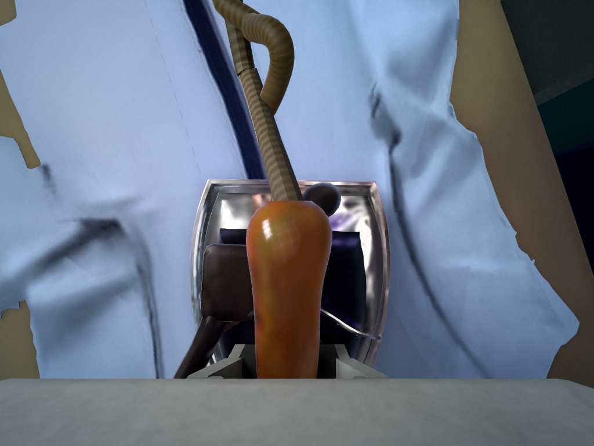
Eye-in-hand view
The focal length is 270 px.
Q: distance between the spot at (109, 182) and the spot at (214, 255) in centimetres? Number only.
15.9
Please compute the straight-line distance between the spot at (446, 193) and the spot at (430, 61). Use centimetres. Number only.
11.9
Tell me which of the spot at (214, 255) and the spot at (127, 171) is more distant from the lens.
spot at (127, 171)
